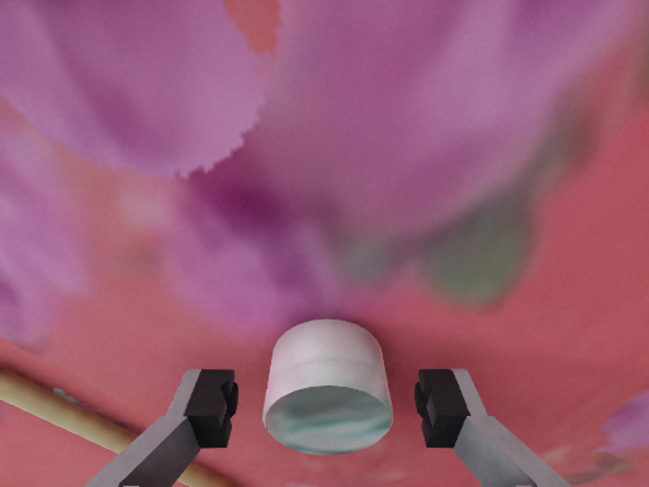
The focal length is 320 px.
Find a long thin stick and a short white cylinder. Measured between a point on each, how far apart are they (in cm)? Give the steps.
Long thin stick: pixel (14, 392), depth: about 12.1 cm
Short white cylinder: pixel (337, 374), depth: about 8.9 cm
Gap in the image plane: about 12.5 cm
Depth gap = 12.1 - 8.9 = 3.2 cm
Straight-line distance = sqrt(gap in the image plane^2 + depth gap^2) = sqrt(12.5^2 + 3.2^2) = 12.9 cm
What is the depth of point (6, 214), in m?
0.089
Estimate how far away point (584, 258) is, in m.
0.097
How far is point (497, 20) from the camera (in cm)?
6.5
